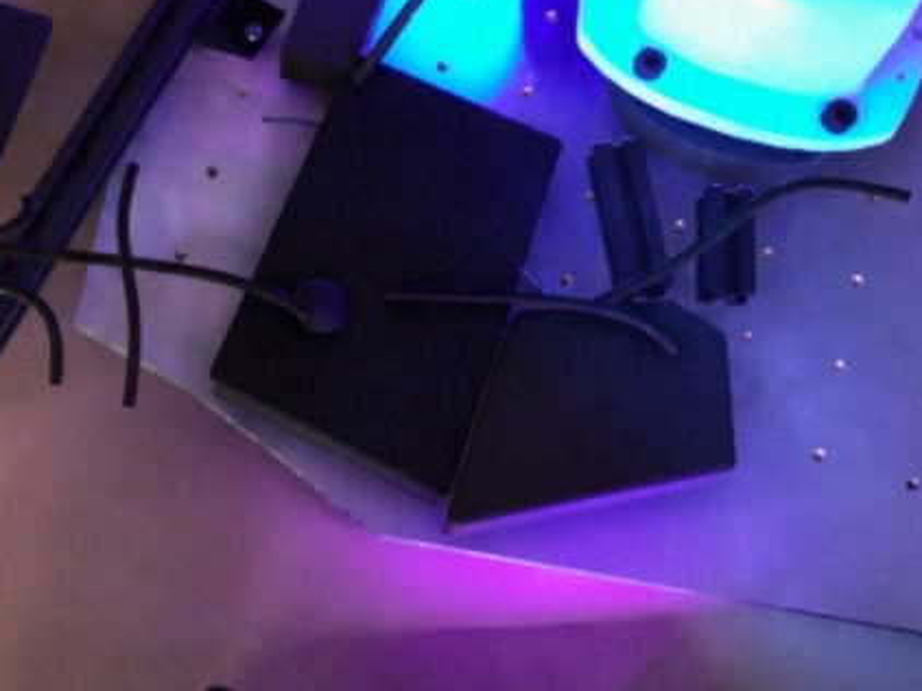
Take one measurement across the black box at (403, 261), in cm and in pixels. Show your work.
True span ~ 16.1 cm
Opposite edges: (322, 450), (472, 102)
Span in the image = sqrt((472 - 322)**2 + (450 - 102)**2) = 379 px
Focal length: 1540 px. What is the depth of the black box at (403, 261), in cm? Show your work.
Distance from the camera = focal length * true span / span in the image = 1540 * 16.1 / 379 = 65.4 cm
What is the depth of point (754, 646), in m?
0.623
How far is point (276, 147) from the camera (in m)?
0.675
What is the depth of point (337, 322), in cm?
61.3
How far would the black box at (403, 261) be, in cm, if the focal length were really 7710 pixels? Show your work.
Distance from the camera = focal length * true span / span in the image = 7710 * 16.1 / 379 = 327.5 cm
